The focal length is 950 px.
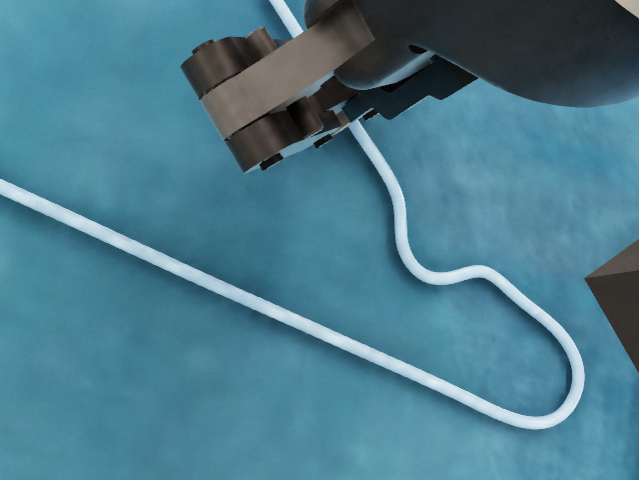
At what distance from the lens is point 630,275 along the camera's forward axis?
0.13m

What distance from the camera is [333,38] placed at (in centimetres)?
17.6

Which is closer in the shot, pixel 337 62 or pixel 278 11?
pixel 337 62

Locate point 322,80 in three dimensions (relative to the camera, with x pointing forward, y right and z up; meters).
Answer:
(0.184, 0.001, 0.031)

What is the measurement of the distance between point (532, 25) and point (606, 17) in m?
0.01

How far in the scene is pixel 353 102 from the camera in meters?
0.23

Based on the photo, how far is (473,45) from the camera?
0.487 feet

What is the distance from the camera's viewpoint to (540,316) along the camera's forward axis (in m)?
0.30

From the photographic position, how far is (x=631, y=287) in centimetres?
12.7

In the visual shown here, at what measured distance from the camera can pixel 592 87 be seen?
0.490 ft

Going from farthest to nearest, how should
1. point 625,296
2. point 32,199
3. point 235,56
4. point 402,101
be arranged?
point 32,199 → point 402,101 → point 235,56 → point 625,296

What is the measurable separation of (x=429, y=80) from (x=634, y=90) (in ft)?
0.17

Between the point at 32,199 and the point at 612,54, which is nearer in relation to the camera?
the point at 612,54

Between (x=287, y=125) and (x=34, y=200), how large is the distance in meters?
0.10

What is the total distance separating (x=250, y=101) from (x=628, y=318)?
0.08 metres

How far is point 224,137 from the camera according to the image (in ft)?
0.61

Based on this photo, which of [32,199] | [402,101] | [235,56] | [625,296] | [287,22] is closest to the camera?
[625,296]

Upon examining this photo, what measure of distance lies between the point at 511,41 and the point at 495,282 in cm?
16.1

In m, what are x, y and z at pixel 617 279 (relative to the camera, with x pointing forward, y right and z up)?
(0.129, 0.041, -0.005)

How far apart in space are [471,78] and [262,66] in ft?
0.14

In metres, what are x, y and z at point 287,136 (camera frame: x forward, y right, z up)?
(0.185, -0.006, 0.020)

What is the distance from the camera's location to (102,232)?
10.34 inches
